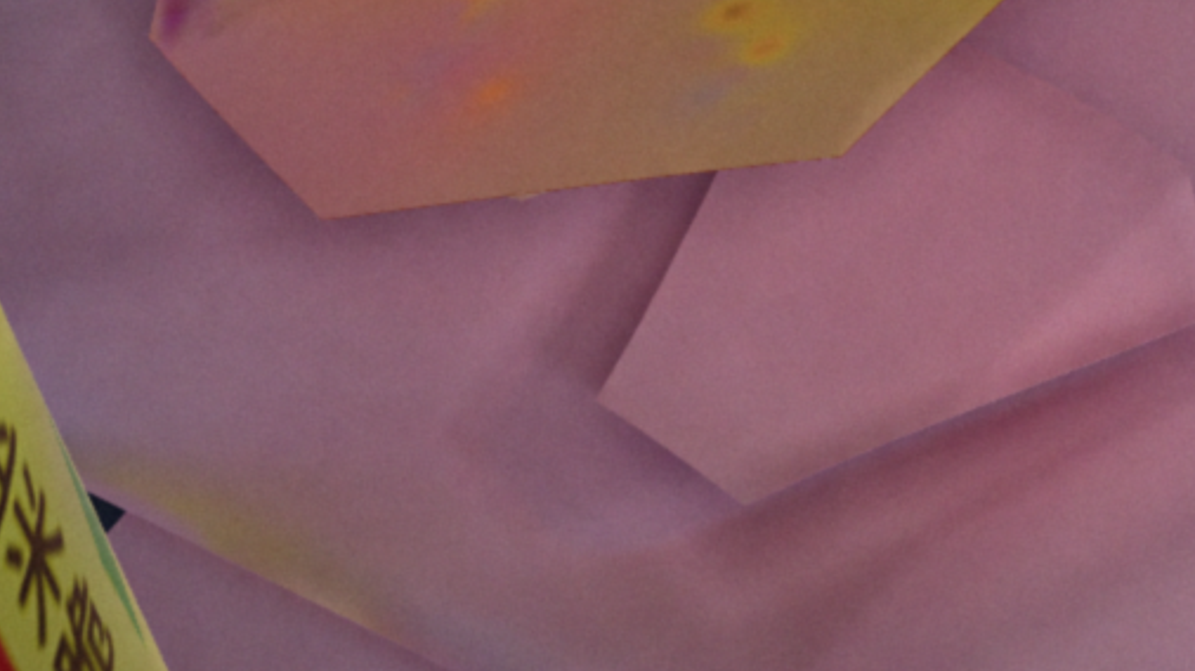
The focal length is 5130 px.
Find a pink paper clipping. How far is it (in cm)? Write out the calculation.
Location: (926, 287)
Edges: (611, 371), (1159, 148)
Span in the image = √((1159 - 611)² + (371 - 148)²) = 592 px
Physical span ≈ 5.3 cm
Distance from the camera = focal length · physical span / span in the image = 5130 · 5.3 / 592 = 45.9 cm
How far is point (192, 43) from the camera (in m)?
0.492
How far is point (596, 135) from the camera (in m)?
0.449
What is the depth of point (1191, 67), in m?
0.466
